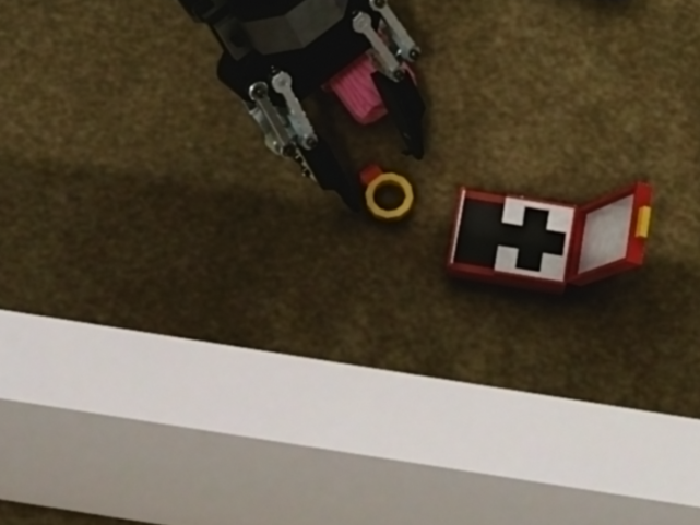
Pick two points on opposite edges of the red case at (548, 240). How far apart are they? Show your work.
Real size ~ 5.2 cm
Endpoints: (547, 200), (550, 293)
Size in pixels = sqrt((550 - 547)**2 + (293 - 200)**2) = 93 px
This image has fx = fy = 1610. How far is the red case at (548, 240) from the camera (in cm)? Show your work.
Depth = focal length * real size / size in pixels = 1610 * 5.2 / 93 = 90.0 cm
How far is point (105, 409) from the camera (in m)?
0.462
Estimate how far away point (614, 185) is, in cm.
92.1
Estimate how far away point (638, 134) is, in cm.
93.0
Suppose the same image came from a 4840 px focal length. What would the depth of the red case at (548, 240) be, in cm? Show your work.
Depth = focal length * real size / size in pixels = 4840 * 5.2 / 93 = 270.6 cm
